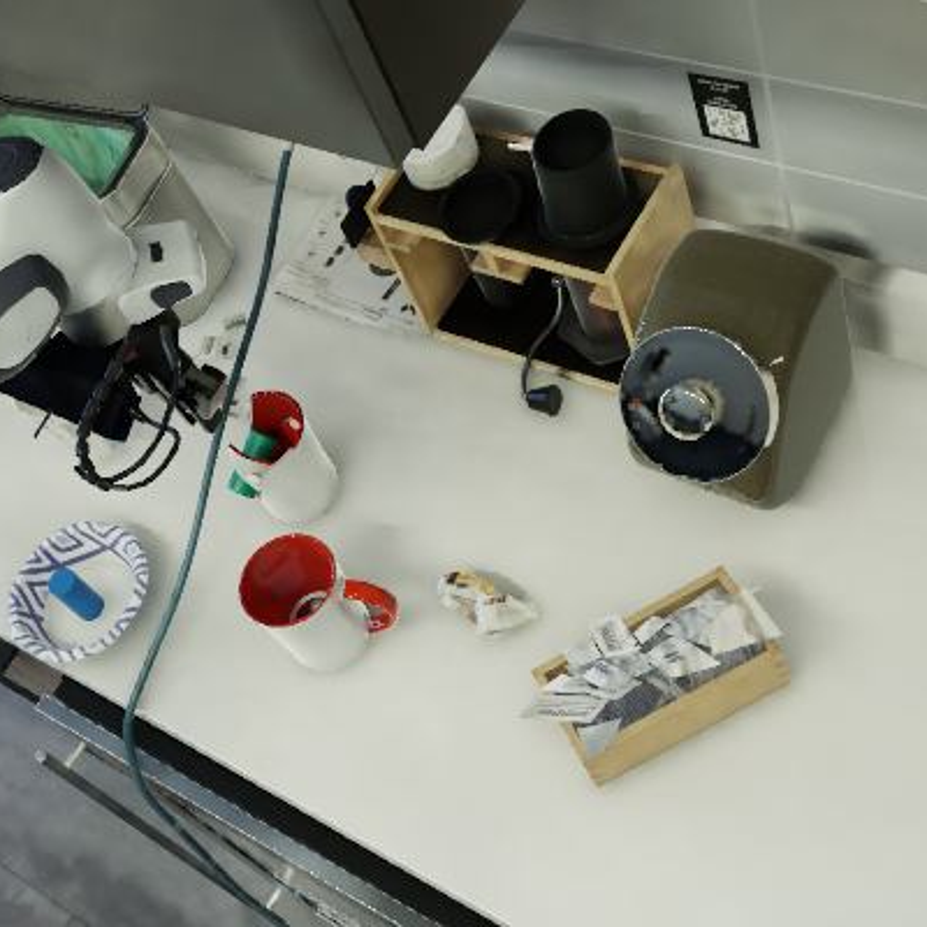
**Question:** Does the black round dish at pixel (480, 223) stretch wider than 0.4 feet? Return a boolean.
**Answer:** False

